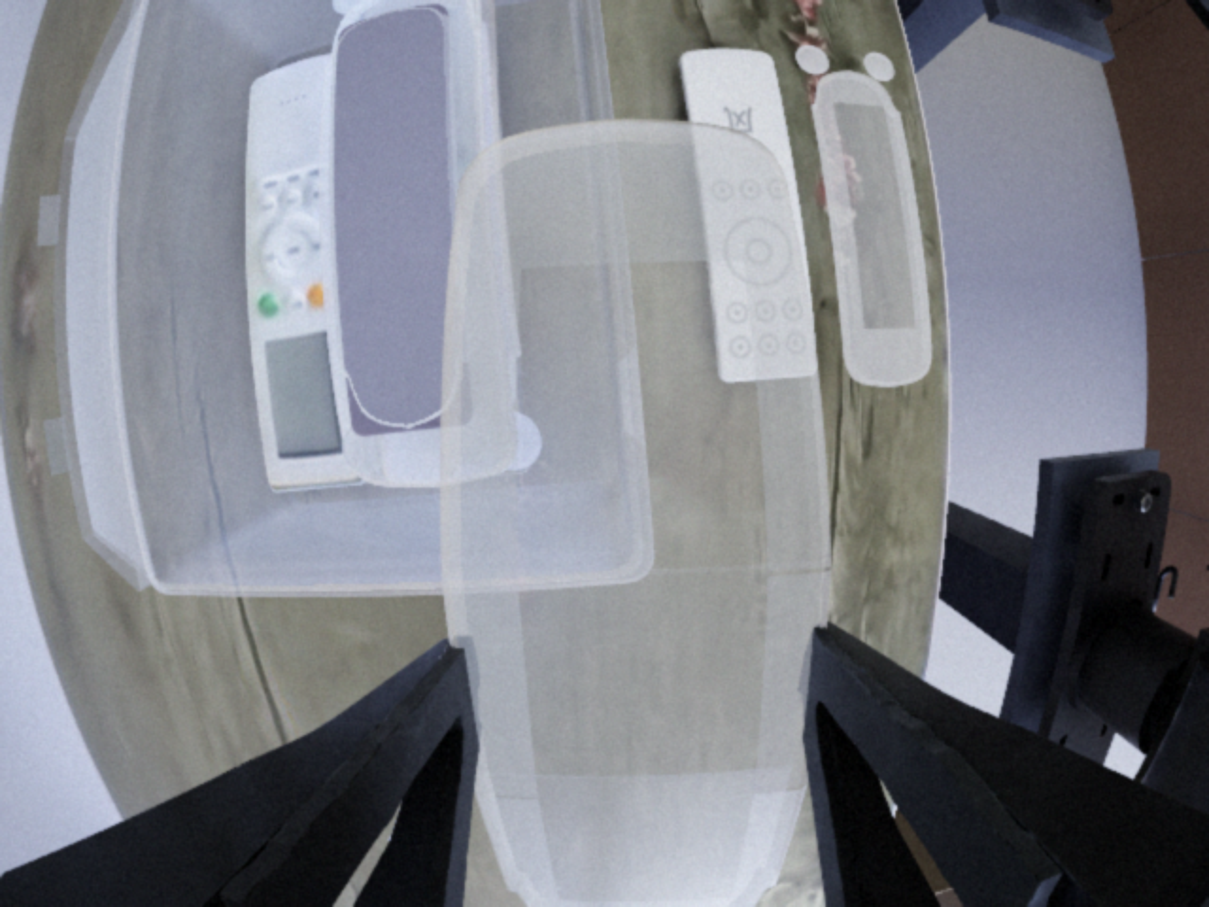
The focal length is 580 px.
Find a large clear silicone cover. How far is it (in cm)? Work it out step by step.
Location: (597, 677)
Endpoints: (440, 513), (828, 513)
Span in pixels = 828 - 440 = 388 px
True span ≈ 6.2 cm
Distance = focal length × true span / span in pixels = 580 × 6.2 / 388 = 9.3 cm
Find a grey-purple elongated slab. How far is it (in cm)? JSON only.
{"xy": [380, 65], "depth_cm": 15.7}
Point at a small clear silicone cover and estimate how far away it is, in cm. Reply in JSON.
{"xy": [843, 99], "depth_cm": 21.6}
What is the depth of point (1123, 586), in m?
0.212
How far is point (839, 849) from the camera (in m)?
0.067
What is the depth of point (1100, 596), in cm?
21.2
